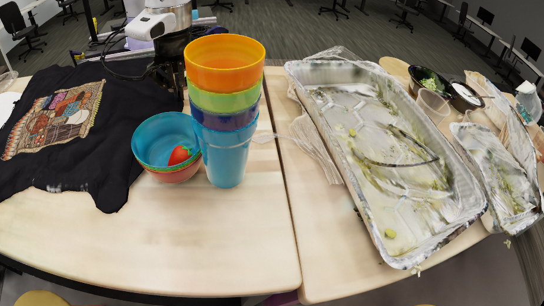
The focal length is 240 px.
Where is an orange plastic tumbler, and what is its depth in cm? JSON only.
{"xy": [245, 64], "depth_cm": 29.7}
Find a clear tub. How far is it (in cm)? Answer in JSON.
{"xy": [428, 102], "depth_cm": 52.9}
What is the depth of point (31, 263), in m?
0.233
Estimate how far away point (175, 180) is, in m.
0.369
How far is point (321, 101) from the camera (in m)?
0.572
